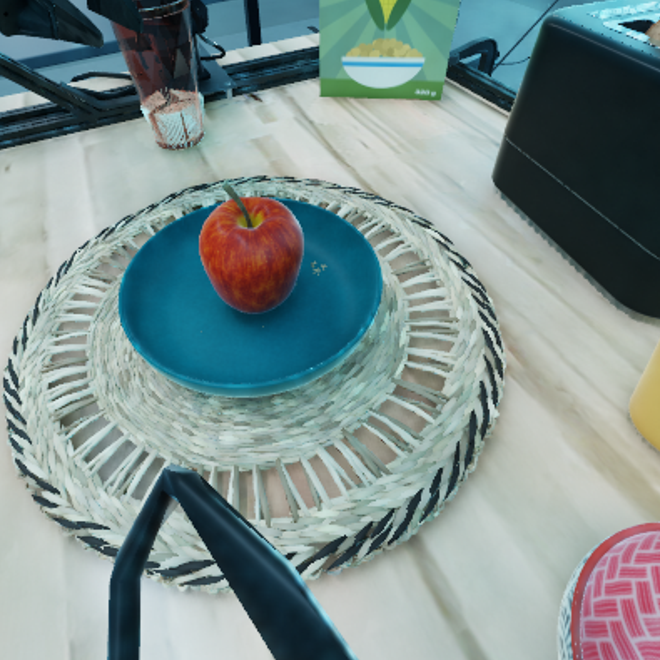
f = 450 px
1. Give the depth of the red apple relative to the camera. I need it in cm. No need to be exact.
29cm.
2. Give me the width of the red apple, please. I need it in cm. No need to be exact.
7cm.
3. distance from the round woven placemat located at x=335, y=406 to the orange red cup located at x=161, y=87? I need it in cm. No need to be exact.
40cm.
